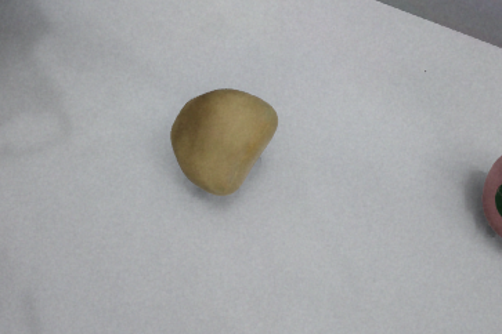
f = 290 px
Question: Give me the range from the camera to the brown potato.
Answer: 14.2 cm, roughly.

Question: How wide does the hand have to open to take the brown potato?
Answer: I'd say 5.0 cm.

